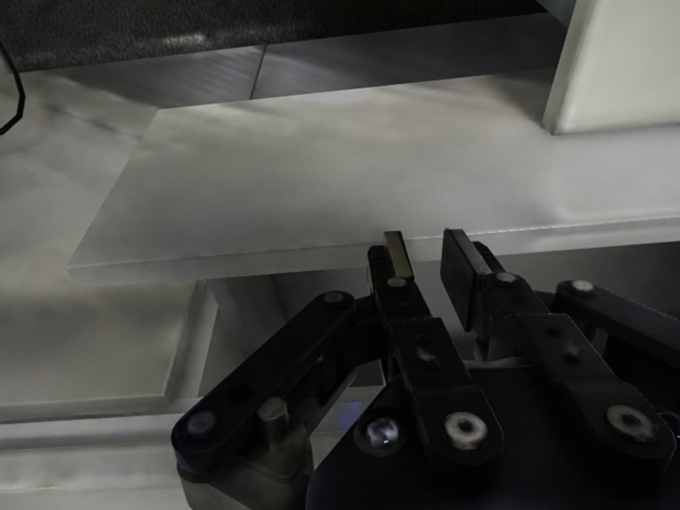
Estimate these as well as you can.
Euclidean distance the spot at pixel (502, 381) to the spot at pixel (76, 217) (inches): 21.0
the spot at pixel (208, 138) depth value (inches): 12.0
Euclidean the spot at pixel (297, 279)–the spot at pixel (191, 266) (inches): 8.2
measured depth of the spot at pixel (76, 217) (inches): 19.5
